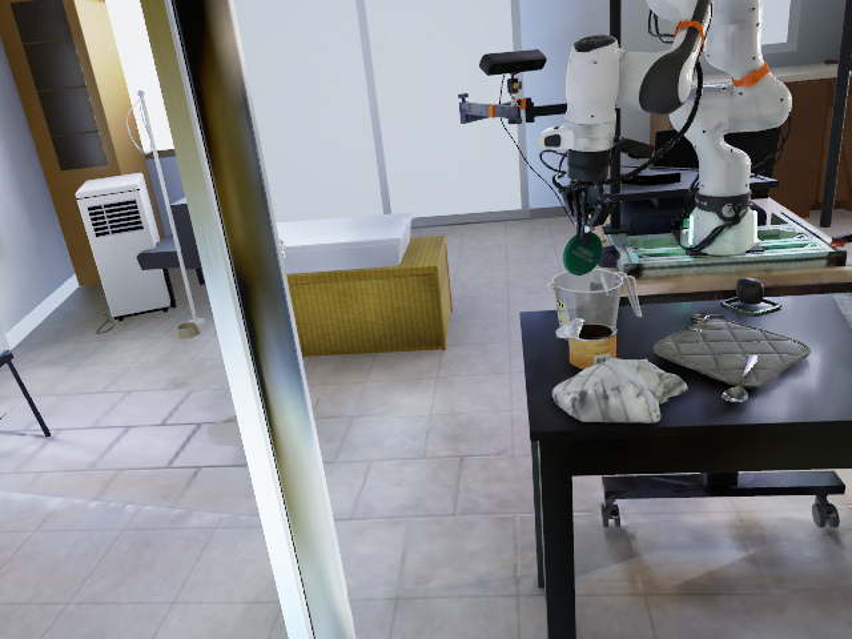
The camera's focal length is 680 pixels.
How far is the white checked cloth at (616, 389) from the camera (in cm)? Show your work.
Actual size: about 21.4 cm
Opposite edges: (552, 388), (685, 392)
Size in pixels = sqrt((685 - 552)^2 + (392 - 388)^2) = 133 px
Depth = focal length * actual size / size in pixels = 680 * 21.4 / 133 = 109.4 cm
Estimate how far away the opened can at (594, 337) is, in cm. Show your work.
Actual size: about 8.9 cm
Opposite edges: (570, 347), (616, 330)
Size in pixels = sqrt((616 - 570)^2 + (347 - 330)^2) = 49 px
Depth = focal length * actual size / size in pixels = 680 * 8.9 / 49 = 123.5 cm
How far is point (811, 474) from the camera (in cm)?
185.2
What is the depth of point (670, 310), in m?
1.435
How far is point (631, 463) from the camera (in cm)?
107.6
